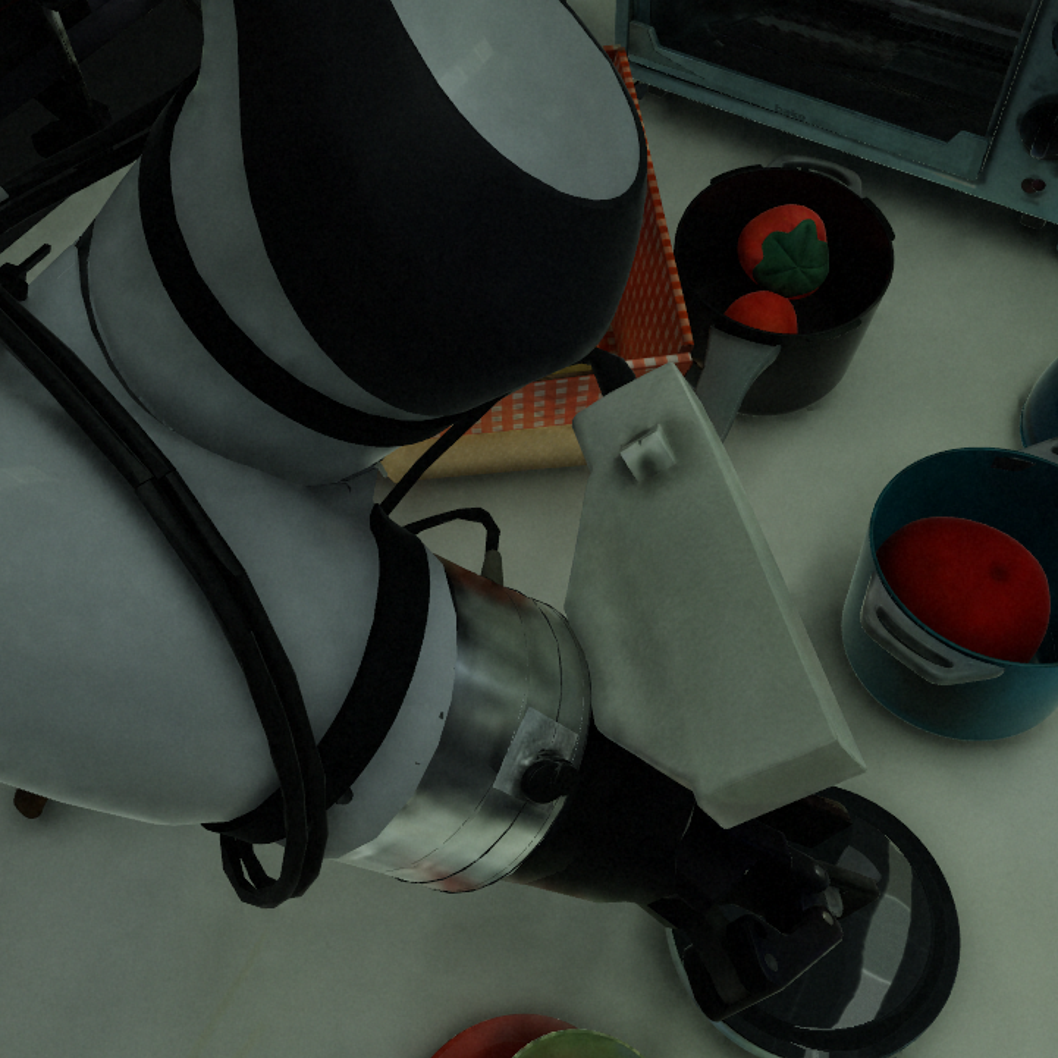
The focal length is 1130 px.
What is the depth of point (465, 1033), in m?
0.451
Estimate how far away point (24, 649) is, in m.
0.216
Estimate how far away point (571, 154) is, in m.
0.222
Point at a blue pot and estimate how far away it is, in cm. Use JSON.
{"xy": [976, 699], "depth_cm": 48.1}
